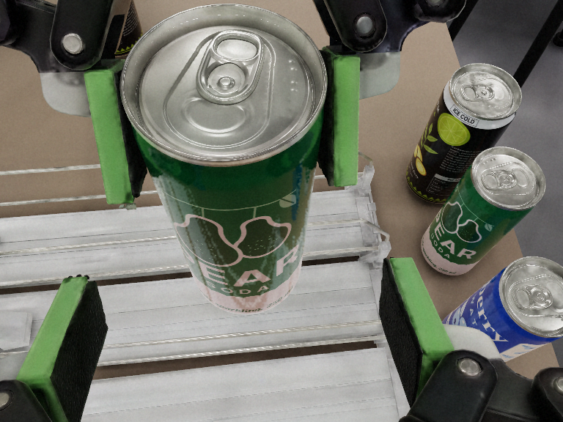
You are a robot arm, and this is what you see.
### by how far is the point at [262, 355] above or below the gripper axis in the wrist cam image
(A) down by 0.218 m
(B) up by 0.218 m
A

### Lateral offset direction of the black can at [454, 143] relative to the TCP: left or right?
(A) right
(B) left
A

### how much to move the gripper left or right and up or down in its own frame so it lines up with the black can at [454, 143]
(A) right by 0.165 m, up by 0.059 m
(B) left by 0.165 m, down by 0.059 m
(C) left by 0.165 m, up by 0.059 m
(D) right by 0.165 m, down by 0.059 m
D

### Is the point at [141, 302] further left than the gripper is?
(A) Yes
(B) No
A

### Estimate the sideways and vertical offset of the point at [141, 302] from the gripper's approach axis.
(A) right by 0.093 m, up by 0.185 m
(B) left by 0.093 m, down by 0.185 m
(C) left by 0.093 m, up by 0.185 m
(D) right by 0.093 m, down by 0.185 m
B

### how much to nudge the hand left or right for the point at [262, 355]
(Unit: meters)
right by 0.007 m

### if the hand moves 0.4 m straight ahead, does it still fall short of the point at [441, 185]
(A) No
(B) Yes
A

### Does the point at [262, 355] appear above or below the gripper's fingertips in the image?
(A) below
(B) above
A

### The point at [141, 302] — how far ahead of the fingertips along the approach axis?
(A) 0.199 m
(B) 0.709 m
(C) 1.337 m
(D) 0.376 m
A

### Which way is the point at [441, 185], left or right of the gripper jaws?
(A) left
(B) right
B

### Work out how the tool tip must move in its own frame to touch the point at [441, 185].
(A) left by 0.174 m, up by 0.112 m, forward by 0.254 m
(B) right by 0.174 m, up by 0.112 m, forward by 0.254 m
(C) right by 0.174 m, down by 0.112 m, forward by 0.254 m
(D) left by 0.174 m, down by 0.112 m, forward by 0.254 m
C

